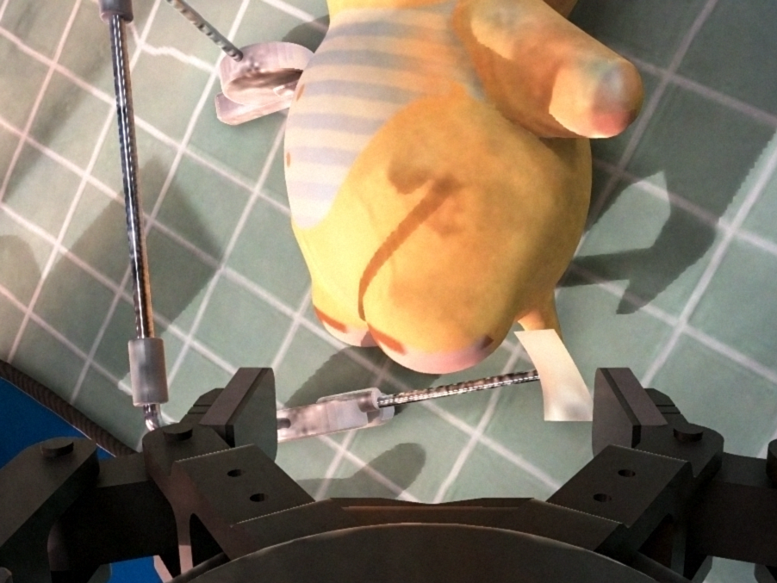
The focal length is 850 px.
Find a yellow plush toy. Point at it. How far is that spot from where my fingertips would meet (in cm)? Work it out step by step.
Where the fingertips would meet: pixel (435, 406), depth ≈ 19.5 cm
Yellow plush toy: pixel (474, 244), depth ≈ 23.2 cm
Forward = object depth - fingertip depth = 23.2 - 19.5 = 3.7 cm
Right of the fingertips ≈ 1.0 cm
Down from the fingertips ≈ -4.0 cm
Distance = √(forward² + right² + down²) = √(3.7² + 1.0² + (-4.0)²) = 5.5 cm
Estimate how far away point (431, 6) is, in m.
0.251
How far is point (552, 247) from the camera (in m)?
0.250
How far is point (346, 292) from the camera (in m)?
0.269
